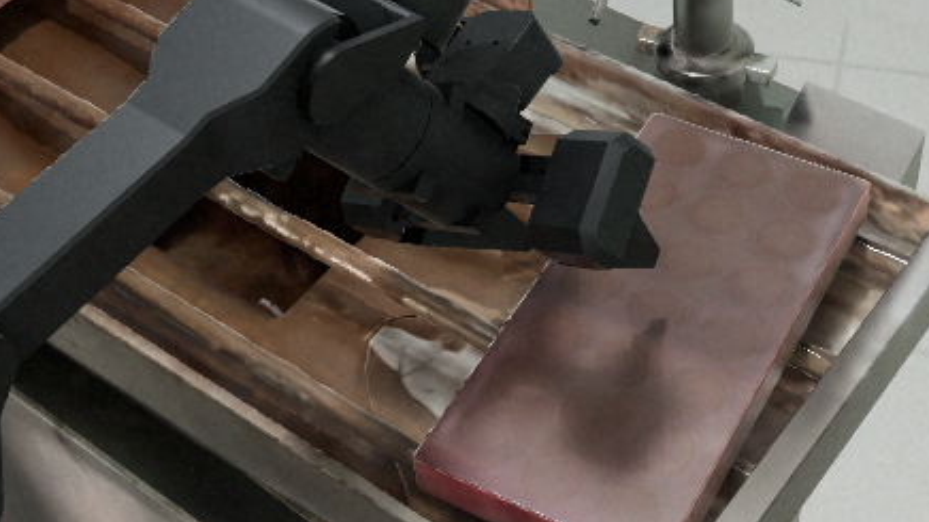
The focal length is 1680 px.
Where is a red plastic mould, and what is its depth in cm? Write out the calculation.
Position in the image: (653, 384)
Edges: (537, 278), (766, 402)
Size in pixels = sqrt((766 - 537)^2 + (402 - 278)^2) = 260 px
Real size ≈ 13.7 cm
Depth = focal length * real size / size in pixels = 1680 * 13.7 / 260 = 88.5 cm
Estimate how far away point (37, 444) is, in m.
1.050
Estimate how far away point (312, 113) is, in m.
0.693
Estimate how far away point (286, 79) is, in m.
0.681
